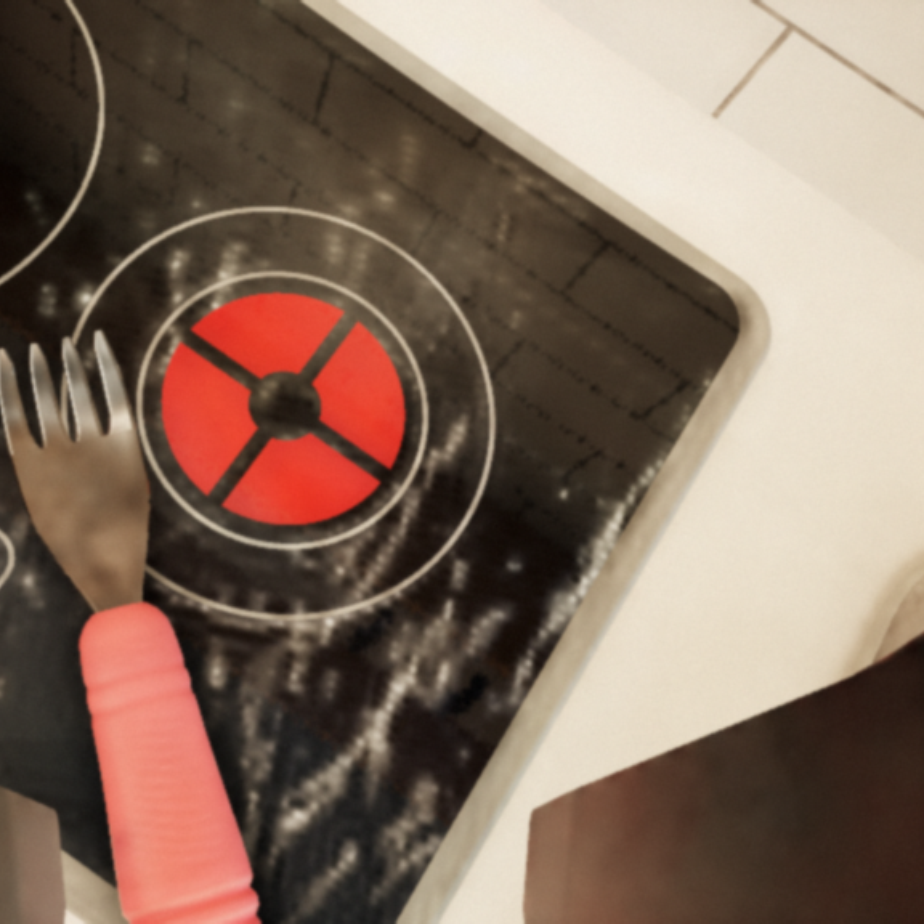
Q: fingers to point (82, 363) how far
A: 0.159 m
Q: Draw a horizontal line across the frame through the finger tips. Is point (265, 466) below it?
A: No
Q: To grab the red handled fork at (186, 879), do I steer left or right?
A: Left
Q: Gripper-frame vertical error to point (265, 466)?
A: 0.019 m down
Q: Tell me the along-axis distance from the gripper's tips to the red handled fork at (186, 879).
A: 0.081 m
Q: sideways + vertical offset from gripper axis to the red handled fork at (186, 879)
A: 0.020 m left / 0.071 m down
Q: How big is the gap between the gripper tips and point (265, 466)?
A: 0.146 m
